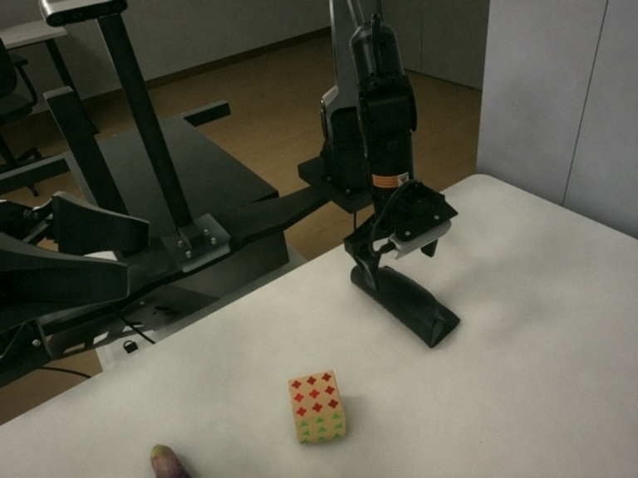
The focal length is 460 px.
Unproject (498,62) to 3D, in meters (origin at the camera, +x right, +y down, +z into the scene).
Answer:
(0.328, -0.322, 0.843)

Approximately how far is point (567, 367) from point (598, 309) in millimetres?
122

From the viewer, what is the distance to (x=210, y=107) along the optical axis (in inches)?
56.81

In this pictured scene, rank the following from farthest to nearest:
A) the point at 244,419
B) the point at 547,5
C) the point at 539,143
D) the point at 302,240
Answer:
the point at 302,240 → the point at 539,143 → the point at 547,5 → the point at 244,419

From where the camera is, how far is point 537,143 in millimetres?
848

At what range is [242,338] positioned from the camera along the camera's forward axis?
698mm

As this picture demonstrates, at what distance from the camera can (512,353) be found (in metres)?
0.620

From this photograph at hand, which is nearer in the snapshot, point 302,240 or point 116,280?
point 116,280

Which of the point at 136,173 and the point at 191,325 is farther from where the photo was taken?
the point at 136,173

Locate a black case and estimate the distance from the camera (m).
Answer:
[438,319], 0.631 m

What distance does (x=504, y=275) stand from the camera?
73.7cm

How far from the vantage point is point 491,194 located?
92.0 centimetres

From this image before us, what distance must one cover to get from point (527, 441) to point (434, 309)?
0.641ft

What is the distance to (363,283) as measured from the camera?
72.3 centimetres

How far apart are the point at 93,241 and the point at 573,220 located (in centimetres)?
78.1

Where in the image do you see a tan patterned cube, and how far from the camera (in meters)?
(324,425), 0.531 meters

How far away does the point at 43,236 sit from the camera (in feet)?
1.149

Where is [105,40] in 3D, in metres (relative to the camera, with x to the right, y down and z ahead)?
(-0.298, -0.279, 0.648)

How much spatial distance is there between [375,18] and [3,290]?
40.0cm
